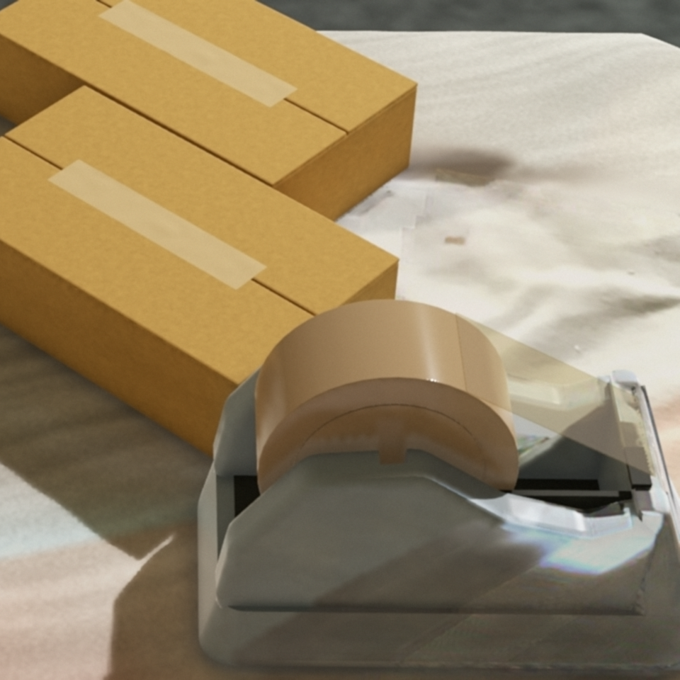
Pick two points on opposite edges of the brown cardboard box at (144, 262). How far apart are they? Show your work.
Real span ≈ 12.9 cm
Endpoints: (75, 371), (212, 155)
Apparent span = √((212 - 75)² + (371 - 155)²) = 256 px
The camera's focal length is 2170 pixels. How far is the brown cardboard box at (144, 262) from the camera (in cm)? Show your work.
Distance = focal length · real span / apparent span = 2170 · 12.9 / 256 = 109.3 cm
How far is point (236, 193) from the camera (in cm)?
104.0
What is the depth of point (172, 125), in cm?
108.0
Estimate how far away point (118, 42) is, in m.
1.13
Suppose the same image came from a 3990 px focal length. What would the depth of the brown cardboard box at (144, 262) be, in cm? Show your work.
Distance = focal length · real span / apparent span = 3990 · 12.9 / 256 = 201.1 cm
